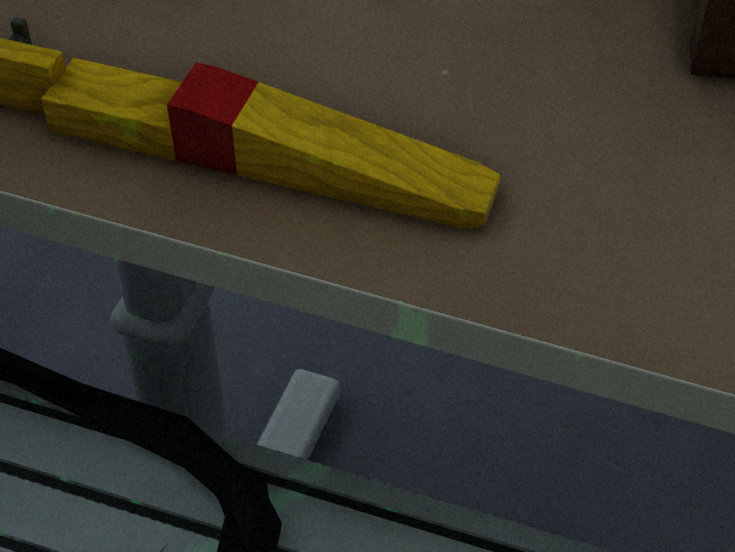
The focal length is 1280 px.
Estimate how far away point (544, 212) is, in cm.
43.3
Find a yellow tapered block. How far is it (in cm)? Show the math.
Location: (326, 147)
Endpoints: (234, 174), (257, 81)
Size in pixels = √((257 - 234)² + (174 - 81)²) = 96 px
Actual size ≈ 3.3 cm
Depth = focal length · actual size / size in pixels = 1280 · 3.3 / 96 = 44.0 cm
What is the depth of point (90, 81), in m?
0.446
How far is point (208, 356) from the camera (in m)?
1.024
